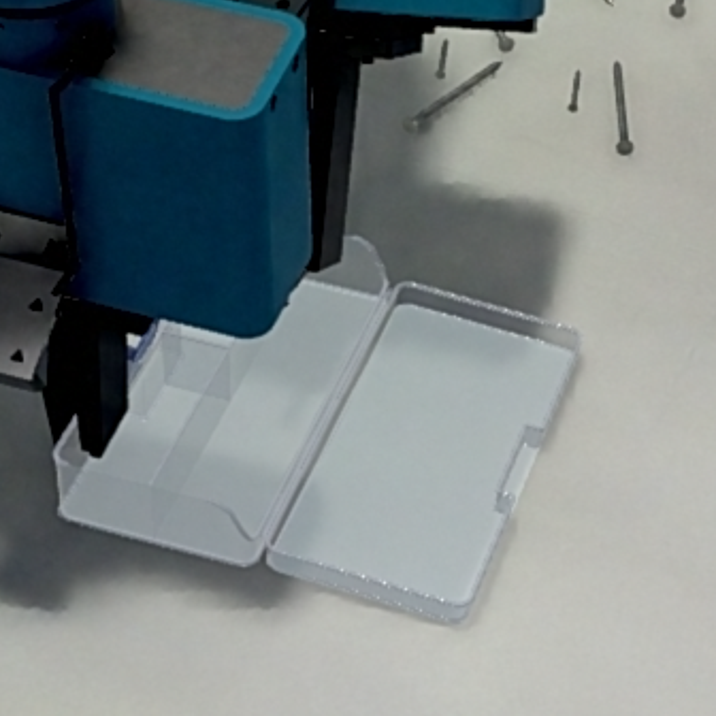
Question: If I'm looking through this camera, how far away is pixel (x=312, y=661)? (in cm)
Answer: From where the picture was taken, pixel (x=312, y=661) is about 75.9 centimeters away.

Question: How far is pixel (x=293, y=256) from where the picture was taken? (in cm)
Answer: The estimated depth of pixel (x=293, y=256) from the camera is 72.8 centimeters.

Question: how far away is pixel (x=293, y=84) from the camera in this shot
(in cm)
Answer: From the viewpoint of this photo, pixel (x=293, y=84) is 68.8 centimeters away.

